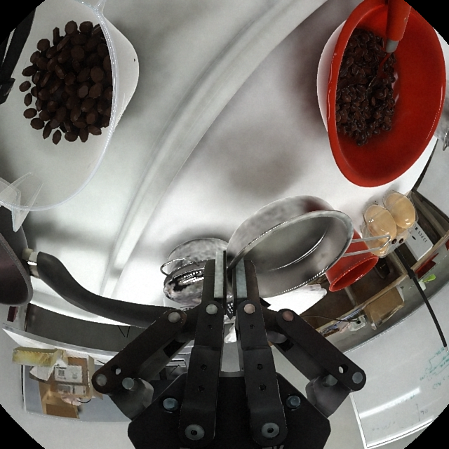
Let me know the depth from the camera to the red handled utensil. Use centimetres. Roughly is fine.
9
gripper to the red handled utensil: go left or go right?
right
